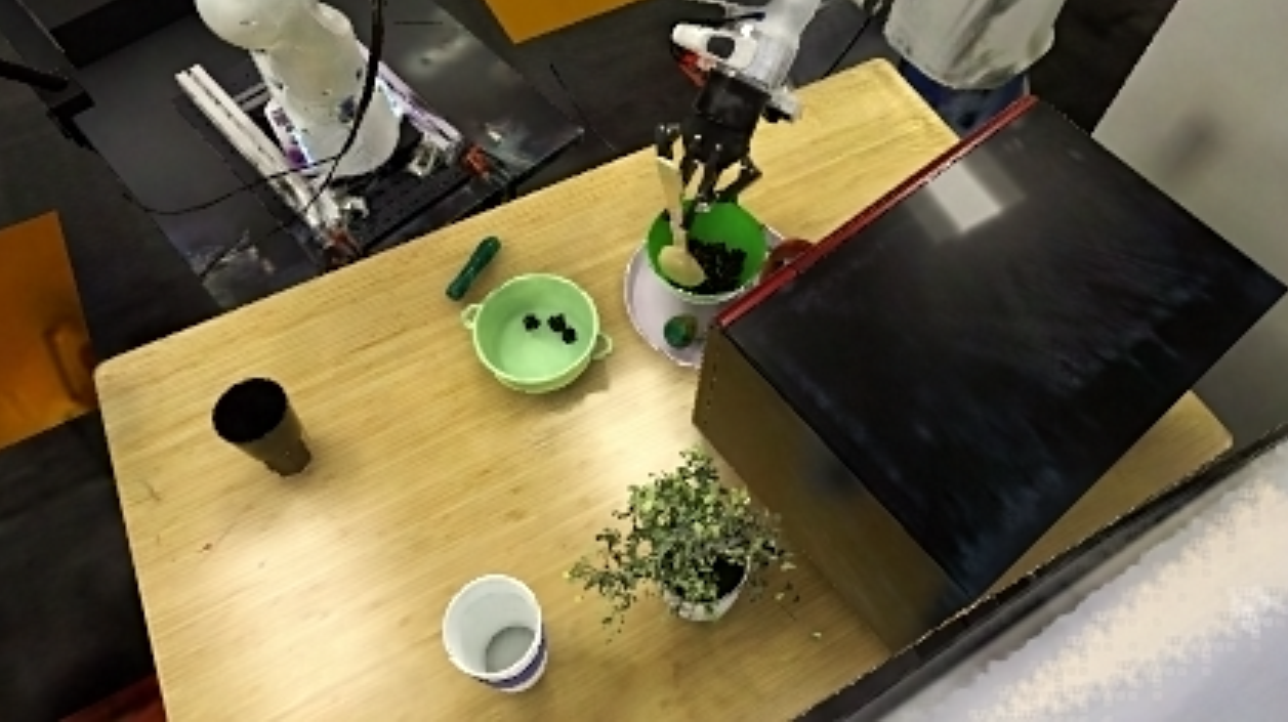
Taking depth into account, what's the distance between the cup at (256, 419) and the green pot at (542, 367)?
33.3 cm

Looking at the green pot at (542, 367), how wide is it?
15.6 cm

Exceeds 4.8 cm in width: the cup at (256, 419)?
yes

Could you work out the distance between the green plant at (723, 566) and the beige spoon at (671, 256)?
38.1 cm

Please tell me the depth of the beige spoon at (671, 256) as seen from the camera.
112.2 cm

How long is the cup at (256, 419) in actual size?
13.1 cm

